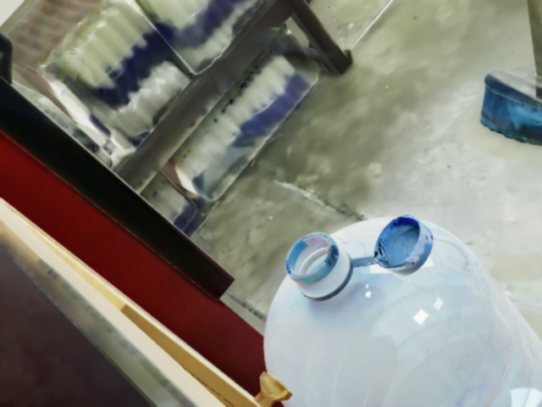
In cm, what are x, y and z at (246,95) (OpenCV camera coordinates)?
(-5.0, -22.3, 173.2)

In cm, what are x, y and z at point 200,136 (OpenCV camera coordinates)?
(-14.3, -13.7, 170.0)

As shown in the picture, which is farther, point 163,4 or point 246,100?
point 246,100

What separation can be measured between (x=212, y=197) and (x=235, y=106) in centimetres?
19.8

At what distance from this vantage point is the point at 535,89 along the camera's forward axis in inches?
51.06

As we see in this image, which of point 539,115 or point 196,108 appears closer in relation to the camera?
point 539,115

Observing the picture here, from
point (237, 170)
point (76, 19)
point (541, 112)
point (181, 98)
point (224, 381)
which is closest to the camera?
point (224, 381)

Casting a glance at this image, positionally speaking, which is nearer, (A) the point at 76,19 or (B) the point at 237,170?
(A) the point at 76,19

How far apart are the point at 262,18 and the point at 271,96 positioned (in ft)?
0.594

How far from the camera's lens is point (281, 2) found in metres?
1.672

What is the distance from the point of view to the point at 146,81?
1591 millimetres

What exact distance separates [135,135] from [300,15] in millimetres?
418

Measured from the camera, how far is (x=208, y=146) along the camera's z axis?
1.719 metres

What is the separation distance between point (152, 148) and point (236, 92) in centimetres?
23.0

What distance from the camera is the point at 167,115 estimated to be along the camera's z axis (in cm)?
163.6

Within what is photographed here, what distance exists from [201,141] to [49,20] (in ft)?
1.231

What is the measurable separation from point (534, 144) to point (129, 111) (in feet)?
2.418

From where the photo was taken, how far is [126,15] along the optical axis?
1528 millimetres

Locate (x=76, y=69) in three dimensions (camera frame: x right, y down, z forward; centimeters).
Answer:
(-35.0, -24.1, 151.1)

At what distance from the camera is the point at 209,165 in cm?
173.3

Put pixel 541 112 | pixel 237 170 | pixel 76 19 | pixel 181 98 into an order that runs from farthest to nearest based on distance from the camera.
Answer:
pixel 237 170 > pixel 181 98 > pixel 76 19 > pixel 541 112

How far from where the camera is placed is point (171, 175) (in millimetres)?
1832

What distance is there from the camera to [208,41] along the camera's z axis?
1.630m
